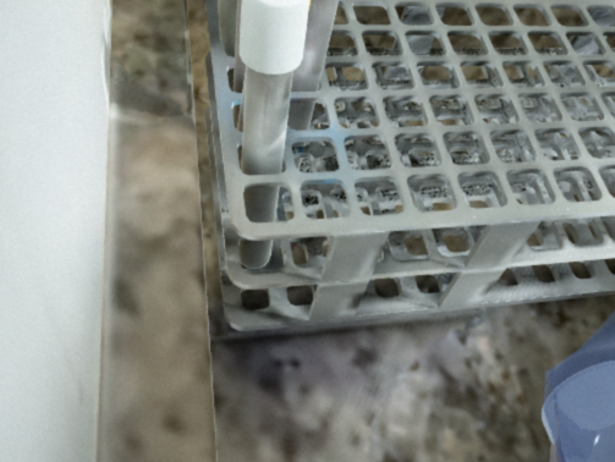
(1) From this vantage point, how far off is the white tube rack at (556, 144) (centimetres)?
Solution: approximately 24.7 cm
(2) From this vantage point, how far off is pixel (603, 21) (centimetres)?
Solution: approximately 26.7 cm
(3) From this vantage point, how far off is pixel (242, 370) (centimetres)?
Solution: approximately 21.8 cm
(4) From this vantage point, how far off is pixel (521, 70) (centimetres)?
Solution: approximately 26.9 cm
(5) From this vantage point, how far off is pixel (47, 183) (centimetres)?
Solution: approximately 9.1 cm
(6) From this vantage point, how far off is pixel (342, 403) (centimetres)?
Solution: approximately 21.6 cm
(7) Can you tell how far pixel (605, 81) is from the camera (centimetres)?
Solution: approximately 27.2 cm
